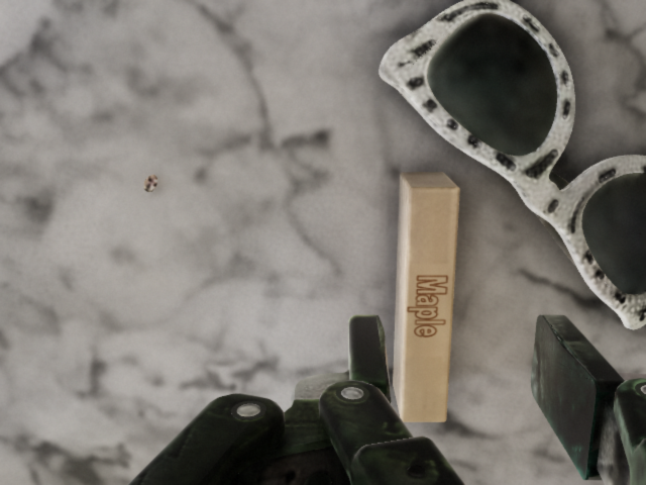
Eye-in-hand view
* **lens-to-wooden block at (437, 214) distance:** 19 cm
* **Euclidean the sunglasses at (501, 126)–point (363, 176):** 5 cm
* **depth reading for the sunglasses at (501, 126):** 19 cm
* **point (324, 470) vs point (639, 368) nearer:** Point (324, 470)
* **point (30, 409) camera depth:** 24 cm
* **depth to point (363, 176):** 21 cm
